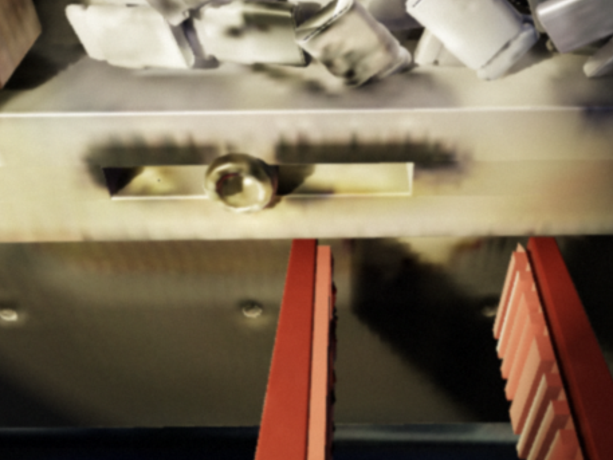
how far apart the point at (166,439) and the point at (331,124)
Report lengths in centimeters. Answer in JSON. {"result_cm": 27.2}
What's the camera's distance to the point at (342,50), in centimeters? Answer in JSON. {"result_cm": 7.5}
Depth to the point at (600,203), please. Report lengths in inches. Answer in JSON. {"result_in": 3.5}
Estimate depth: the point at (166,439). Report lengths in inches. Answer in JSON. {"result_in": 12.5}
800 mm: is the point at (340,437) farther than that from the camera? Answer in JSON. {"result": false}
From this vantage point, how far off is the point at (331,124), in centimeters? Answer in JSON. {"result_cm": 8.0}
